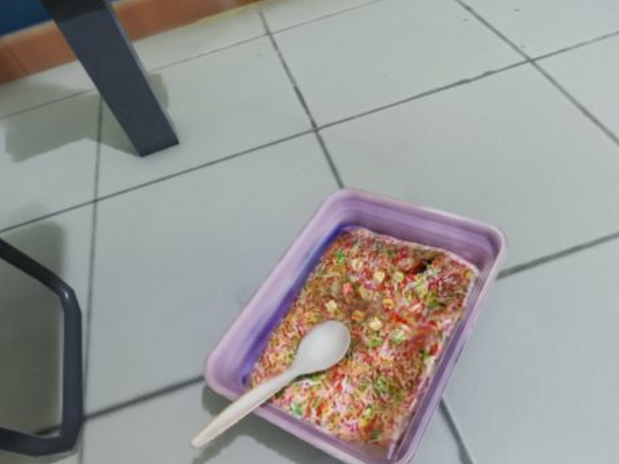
(1) Which sits in front relative to the camera, point [141, 268] or the purple plastic container seen at [359, 406]?
Solution: the purple plastic container seen at [359, 406]
(2) From where the camera sits, does point [291, 425] lie nearer than the white plastic spoon seen at [316, 356]?
Solution: yes
(3) Find the depth of point [149, 37]. Round it.
Solution: 91 cm
(4) Point [206, 109] and point [141, 186]: which of them is farther from the lens?
Solution: point [206, 109]
(5) If you stretched a string from the white plastic spoon seen at [316, 356] straight to point [291, 425], how long would it be? Round it.
Solution: 7 cm
(6) Give me the range from the camera to point [438, 68]. Round it.
Solution: 63 cm
(7) How far does point [361, 127] lie from the point of view of this shot? Round it.
Solution: 57 cm
